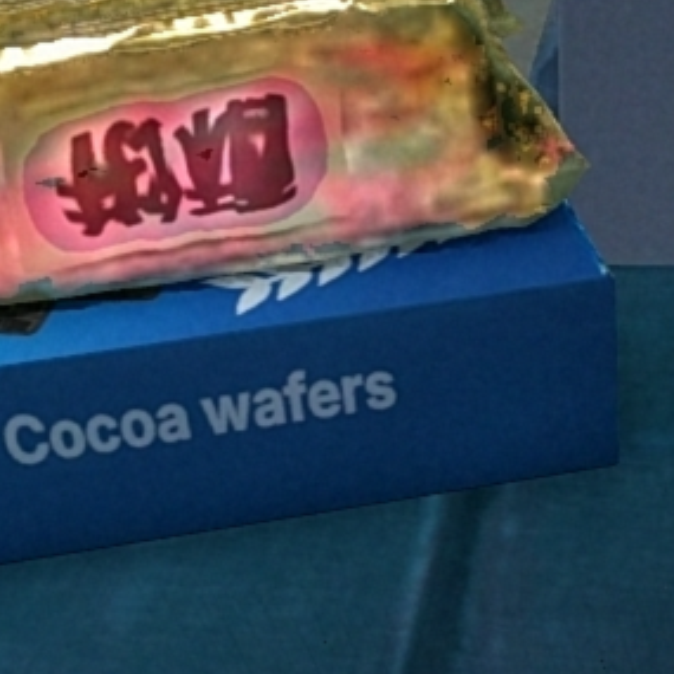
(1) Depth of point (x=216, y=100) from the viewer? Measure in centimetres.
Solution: 33.2
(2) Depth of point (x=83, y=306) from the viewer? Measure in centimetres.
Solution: 34.5
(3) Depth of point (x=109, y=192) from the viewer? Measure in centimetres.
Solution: 33.5
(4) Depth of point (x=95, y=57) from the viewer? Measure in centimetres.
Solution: 32.5
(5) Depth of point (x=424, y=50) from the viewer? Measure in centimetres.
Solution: 33.6
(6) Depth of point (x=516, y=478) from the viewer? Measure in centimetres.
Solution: 36.3
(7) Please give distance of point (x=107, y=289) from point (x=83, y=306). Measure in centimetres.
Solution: 0.6
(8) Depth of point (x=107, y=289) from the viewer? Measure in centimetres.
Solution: 34.3
